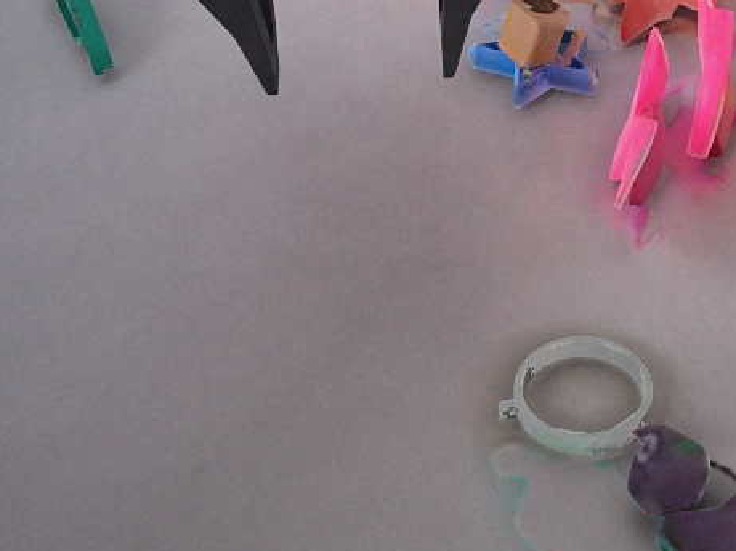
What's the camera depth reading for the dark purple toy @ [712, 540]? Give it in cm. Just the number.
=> 42.8
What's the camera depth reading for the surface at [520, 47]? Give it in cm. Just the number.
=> 58.8
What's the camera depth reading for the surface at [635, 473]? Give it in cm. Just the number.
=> 44.0
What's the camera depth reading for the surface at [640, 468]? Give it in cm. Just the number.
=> 43.9
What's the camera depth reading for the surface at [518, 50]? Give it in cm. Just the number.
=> 58.9
